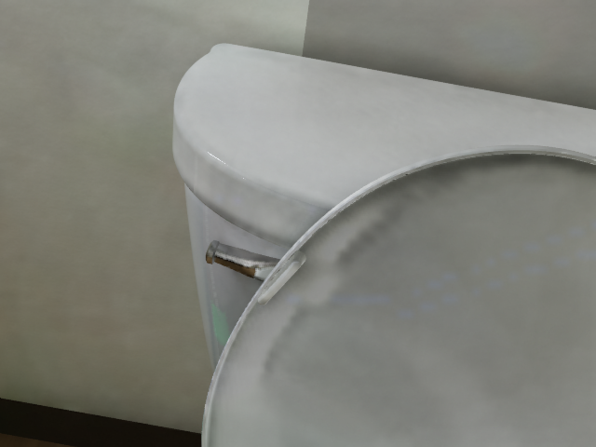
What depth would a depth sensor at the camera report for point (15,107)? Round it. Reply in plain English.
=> The camera's distance to point (15,107) comes out to 64 cm.
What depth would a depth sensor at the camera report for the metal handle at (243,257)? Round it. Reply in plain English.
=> The camera's distance to the metal handle at (243,257) comes out to 42 cm.
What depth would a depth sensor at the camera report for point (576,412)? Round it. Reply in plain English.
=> The camera's distance to point (576,412) comes out to 42 cm.
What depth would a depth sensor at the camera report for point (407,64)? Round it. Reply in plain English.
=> The camera's distance to point (407,64) comes out to 56 cm.
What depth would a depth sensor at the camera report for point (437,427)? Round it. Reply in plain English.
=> The camera's distance to point (437,427) comes out to 45 cm.
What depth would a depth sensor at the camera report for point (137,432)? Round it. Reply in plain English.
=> The camera's distance to point (137,432) comes out to 102 cm.
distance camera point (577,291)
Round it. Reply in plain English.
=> As far as I can tell, point (577,291) is 37 cm from the camera.
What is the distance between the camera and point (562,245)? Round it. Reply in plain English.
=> Point (562,245) is at a depth of 36 cm.
